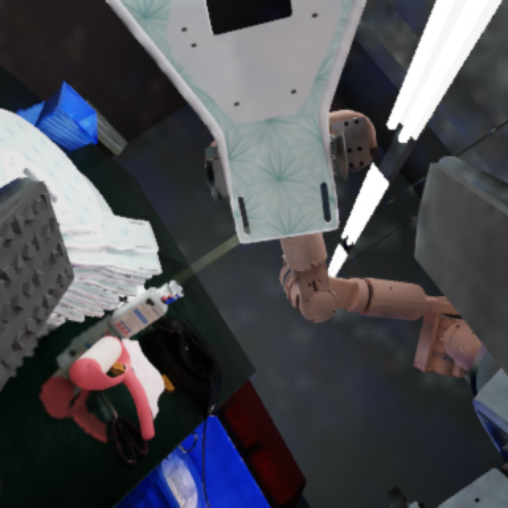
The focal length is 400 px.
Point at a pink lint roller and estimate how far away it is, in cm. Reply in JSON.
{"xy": [90, 379], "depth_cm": 57.3}
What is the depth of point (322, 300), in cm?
66.1
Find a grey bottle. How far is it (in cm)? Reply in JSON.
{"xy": [142, 316], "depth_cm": 81.4}
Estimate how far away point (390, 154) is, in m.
1.026
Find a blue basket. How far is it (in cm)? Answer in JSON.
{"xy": [70, 127], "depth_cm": 118.9}
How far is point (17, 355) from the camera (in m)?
0.071
